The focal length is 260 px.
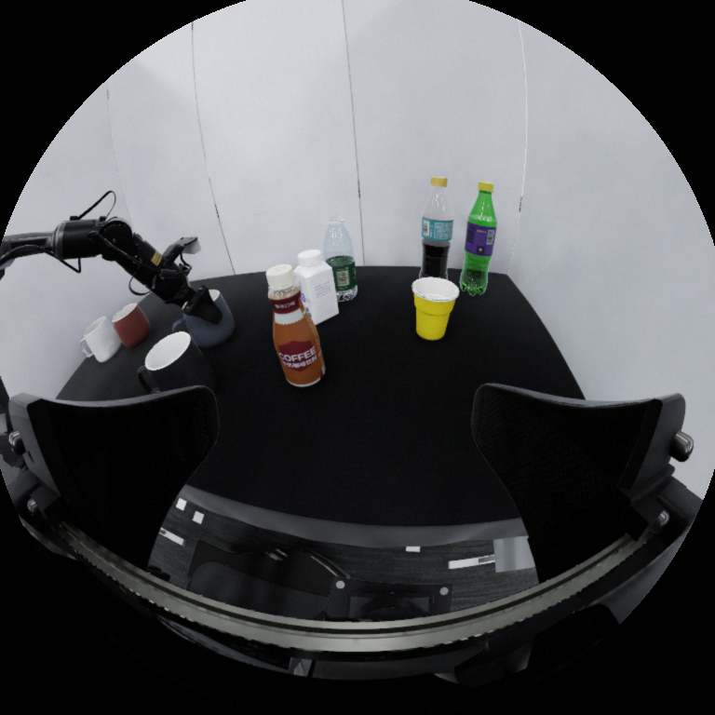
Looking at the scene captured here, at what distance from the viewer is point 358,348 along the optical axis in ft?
1.338

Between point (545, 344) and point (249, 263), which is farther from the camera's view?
point (249, 263)

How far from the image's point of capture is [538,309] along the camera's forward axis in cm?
46.7

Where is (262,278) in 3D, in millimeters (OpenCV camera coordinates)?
(-262, -216, 652)

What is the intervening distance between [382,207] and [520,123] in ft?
1.374

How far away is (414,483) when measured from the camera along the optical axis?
9.59 inches

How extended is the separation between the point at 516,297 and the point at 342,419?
48.4 cm

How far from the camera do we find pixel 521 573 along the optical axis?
0.576m

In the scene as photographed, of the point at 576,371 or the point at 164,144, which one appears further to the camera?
the point at 164,144

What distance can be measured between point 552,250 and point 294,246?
2.056 feet

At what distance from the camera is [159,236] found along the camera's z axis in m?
0.625

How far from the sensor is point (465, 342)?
40.3 centimetres

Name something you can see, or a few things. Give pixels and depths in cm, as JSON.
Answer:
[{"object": "dark cola bottle", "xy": [438, 251], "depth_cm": 45.4}, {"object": "orange coffee bottle", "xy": [293, 320], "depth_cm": 28.3}, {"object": "water bottle", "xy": [337, 239], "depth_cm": 43.1}, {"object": "green soda bottle", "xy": [485, 240], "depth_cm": 42.0}, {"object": "white cup", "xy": [103, 348], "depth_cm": 42.6}, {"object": "yellow cup", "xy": [434, 290], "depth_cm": 40.6}]

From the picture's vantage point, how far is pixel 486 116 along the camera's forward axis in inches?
13.41

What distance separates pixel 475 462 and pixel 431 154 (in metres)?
0.604

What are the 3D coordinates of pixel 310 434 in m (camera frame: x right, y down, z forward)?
(-0.057, 0.092, 0.298)

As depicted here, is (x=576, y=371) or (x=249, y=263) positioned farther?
(x=249, y=263)

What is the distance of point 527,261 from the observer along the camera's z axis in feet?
1.608
